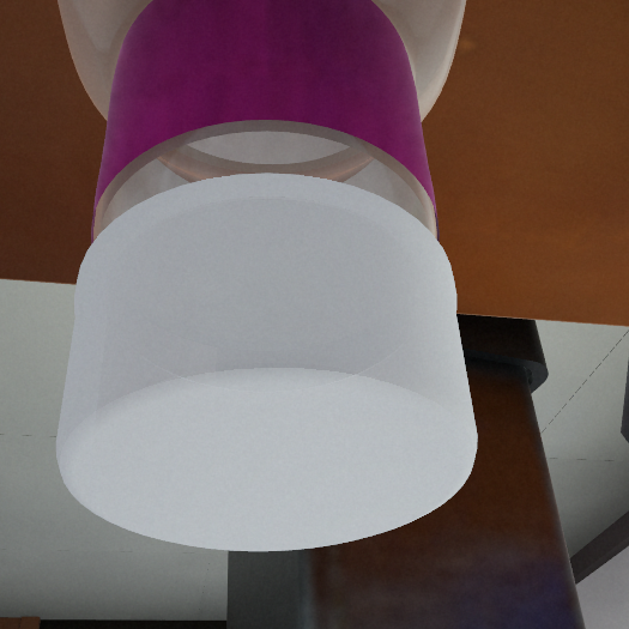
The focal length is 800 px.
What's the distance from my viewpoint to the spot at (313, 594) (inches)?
It's about 13.0 inches away.

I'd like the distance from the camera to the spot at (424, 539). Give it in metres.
Roughly 0.356 metres.

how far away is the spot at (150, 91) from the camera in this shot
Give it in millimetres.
Close to 84 millimetres.

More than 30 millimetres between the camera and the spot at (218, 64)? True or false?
True.

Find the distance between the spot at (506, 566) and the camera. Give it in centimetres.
Roughly 36.4 centimetres from the viewpoint.

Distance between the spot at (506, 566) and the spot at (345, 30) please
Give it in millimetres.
approx 324 millimetres

